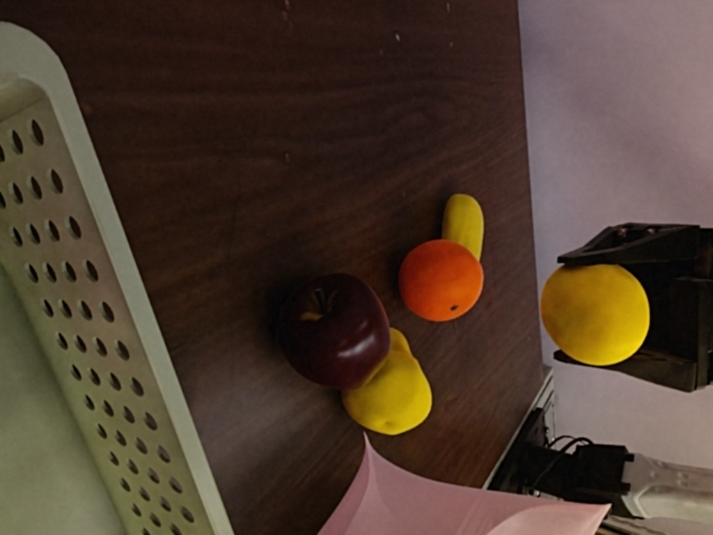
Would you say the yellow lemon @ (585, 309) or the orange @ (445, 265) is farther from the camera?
the orange
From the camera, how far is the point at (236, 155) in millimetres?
294 mm
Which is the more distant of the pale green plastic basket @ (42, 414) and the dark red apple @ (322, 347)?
the dark red apple
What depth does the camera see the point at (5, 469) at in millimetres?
203 mm
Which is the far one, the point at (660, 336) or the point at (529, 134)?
the point at (529, 134)
